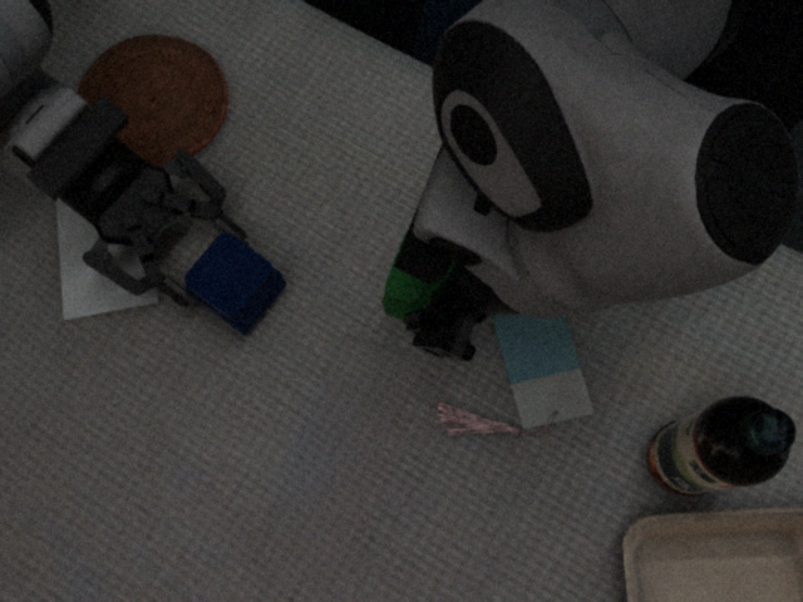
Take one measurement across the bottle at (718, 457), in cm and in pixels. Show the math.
True span ≈ 6.0 cm
Edges: (697, 411), (732, 486)
Apparent span = √((732 - 697)² + (486 - 411)²) = 83 px
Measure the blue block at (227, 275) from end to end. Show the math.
True span ≈ 7.8 cm
Edges: (202, 255), (267, 308)
Apparent span = √((267 - 202)² + (308 - 255)²) = 84 px
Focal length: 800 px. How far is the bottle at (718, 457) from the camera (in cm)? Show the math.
Distance = focal length × true span / apparent span = 800 × 6.0 / 83 = 57.8 cm
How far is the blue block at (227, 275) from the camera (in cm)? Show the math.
Distance = focal length × true span / apparent span = 800 × 7.8 / 84 = 74.3 cm
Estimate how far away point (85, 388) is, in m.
0.75
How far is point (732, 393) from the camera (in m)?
0.74
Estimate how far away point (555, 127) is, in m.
0.36
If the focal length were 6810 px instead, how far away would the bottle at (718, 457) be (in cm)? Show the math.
Distance = focal length × true span / apparent span = 6810 × 6.0 / 83 = 492.3 cm
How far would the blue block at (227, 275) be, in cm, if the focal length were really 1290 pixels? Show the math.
Distance = focal length × true span / apparent span = 1290 × 7.8 / 84 = 119.8 cm
